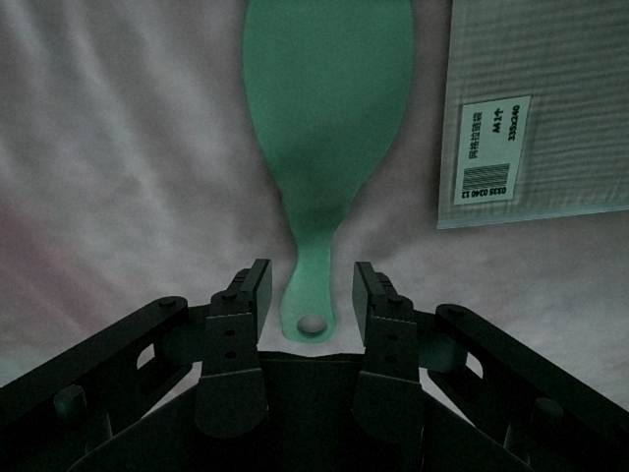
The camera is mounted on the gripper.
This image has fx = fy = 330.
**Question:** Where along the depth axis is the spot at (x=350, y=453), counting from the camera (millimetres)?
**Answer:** approx. 56 mm

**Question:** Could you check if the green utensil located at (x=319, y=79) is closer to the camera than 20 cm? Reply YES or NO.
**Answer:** YES

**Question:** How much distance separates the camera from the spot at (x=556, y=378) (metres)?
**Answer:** approx. 0.077 m

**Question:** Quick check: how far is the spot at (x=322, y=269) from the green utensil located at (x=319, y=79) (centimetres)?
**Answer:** approx. 9.1 cm

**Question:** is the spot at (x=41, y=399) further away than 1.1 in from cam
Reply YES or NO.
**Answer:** YES

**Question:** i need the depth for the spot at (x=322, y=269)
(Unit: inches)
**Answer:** approx. 6.8 in

